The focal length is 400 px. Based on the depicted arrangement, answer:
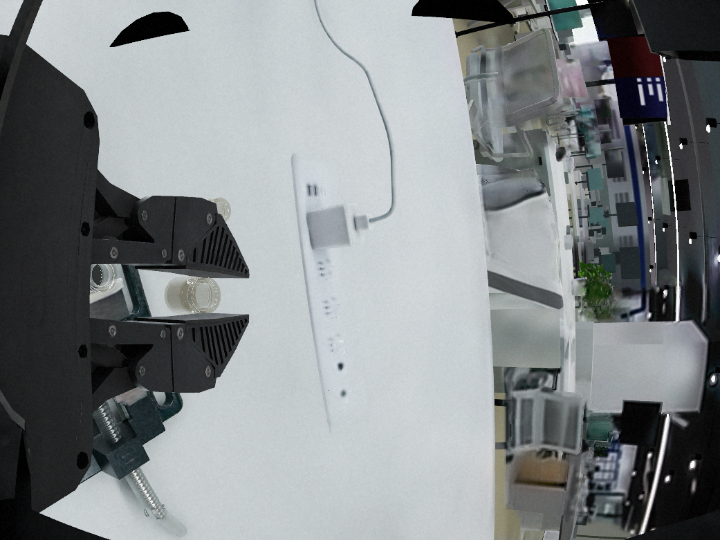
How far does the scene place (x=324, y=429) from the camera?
0.42m

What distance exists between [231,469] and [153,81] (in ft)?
1.07

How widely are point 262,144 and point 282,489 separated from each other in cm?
33.8

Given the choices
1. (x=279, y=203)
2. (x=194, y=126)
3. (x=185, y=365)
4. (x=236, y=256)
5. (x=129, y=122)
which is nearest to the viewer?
(x=185, y=365)

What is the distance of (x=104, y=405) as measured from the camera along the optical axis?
197mm

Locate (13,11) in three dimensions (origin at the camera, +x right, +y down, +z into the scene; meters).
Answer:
(-0.236, -0.168, 0.158)

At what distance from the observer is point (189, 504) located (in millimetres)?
272

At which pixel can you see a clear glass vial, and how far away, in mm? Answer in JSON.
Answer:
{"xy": [200, 294], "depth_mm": 219}

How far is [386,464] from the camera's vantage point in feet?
1.70

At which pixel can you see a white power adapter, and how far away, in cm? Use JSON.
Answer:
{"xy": [323, 233], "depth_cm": 39.9}

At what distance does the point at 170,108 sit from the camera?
0.911 feet

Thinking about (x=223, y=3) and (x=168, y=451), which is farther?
(x=223, y=3)

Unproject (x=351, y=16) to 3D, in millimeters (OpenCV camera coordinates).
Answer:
(-17, -354, 487)

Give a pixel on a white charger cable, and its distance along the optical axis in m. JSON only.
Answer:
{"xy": [361, 225], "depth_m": 0.383}

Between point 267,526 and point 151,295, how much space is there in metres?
0.25

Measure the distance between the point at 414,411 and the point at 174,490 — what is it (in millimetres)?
404

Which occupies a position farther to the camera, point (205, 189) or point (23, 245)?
point (205, 189)

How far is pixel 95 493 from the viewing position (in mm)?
209

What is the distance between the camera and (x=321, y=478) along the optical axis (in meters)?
0.41

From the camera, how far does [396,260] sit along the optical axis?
563mm
